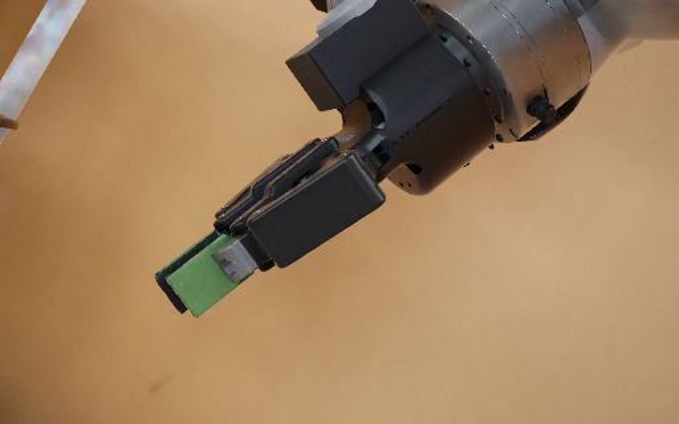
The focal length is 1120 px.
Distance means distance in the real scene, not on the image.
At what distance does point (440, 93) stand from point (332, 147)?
2.27 inches

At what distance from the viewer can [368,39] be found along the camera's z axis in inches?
20.91

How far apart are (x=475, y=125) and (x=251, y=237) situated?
0.400 ft

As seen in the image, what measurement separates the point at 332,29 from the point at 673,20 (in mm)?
157

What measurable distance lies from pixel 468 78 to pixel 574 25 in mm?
59

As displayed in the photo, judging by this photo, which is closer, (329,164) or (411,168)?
(329,164)

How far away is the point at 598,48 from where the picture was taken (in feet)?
1.81

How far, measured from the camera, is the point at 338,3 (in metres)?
0.54

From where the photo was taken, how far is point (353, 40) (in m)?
0.53

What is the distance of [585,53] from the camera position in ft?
1.79

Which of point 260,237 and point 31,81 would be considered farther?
point 31,81

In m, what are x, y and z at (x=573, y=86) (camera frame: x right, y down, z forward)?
(0.117, -0.063, 0.557)

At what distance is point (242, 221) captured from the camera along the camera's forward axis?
51.4 cm

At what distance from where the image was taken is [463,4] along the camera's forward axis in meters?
0.54

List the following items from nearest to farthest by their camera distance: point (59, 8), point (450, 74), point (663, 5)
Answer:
point (663, 5) → point (450, 74) → point (59, 8)

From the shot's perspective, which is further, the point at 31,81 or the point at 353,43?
the point at 31,81

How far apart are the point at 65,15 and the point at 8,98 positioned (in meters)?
0.06

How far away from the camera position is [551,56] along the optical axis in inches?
21.11

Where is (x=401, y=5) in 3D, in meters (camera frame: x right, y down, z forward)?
(0.030, -0.099, 0.535)

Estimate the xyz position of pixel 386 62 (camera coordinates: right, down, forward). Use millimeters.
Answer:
(23, -71, 534)

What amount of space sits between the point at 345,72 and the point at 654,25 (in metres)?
0.14

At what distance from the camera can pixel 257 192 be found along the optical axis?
1.814 ft

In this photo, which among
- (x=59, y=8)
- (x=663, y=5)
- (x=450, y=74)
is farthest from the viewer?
(x=59, y=8)
